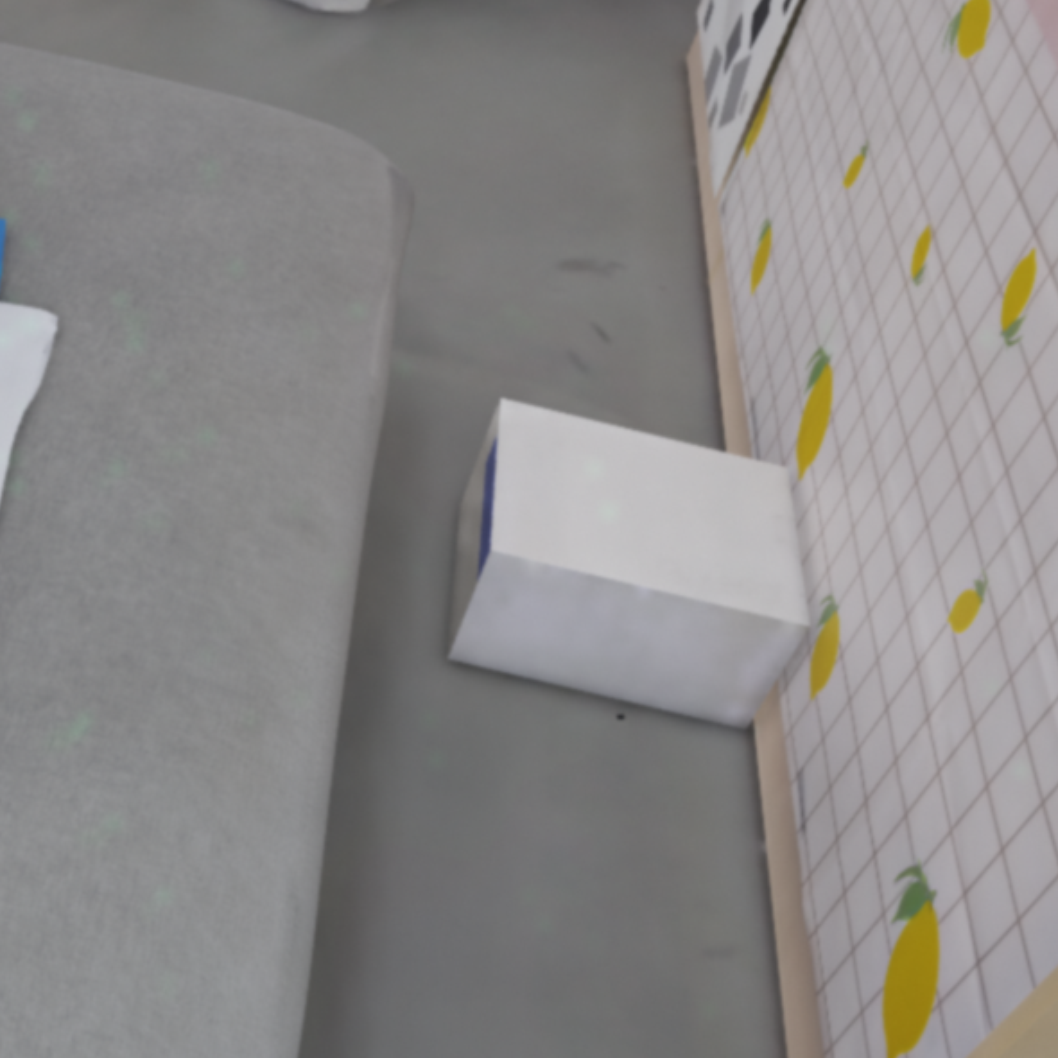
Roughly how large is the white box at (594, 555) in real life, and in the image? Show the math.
True size ≈ 31.9 cm
Opposite edges: (459, 524), (806, 606)
Size in the image = sqrt((806 - 459)^2 + (606 - 524)^2) = 357 px
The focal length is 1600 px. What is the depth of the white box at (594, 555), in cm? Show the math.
Distance = focal length * true size / size in the image = 1600 * 31.9 / 357 = 143.0 cm
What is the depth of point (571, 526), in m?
1.39
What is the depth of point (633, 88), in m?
2.33
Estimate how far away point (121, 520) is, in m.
0.97
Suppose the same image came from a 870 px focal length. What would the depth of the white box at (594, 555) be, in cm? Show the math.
Distance = focal length * true size / size in the image = 870 * 31.9 / 357 = 77.7 cm
